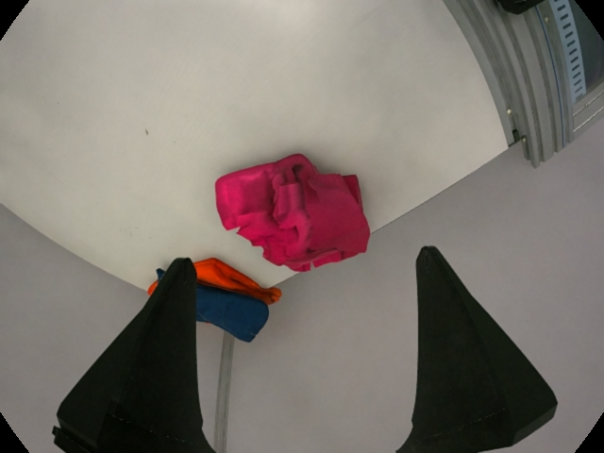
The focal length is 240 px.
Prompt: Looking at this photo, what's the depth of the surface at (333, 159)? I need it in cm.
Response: 23.6 centimetres

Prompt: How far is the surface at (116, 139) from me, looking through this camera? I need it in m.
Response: 0.203 metres

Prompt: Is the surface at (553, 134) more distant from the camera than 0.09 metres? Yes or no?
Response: Yes

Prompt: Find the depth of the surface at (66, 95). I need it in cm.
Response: 14.9 centimetres

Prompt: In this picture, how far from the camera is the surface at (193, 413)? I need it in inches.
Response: 3.0 inches

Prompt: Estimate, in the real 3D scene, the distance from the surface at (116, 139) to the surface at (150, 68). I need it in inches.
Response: 3.8 inches

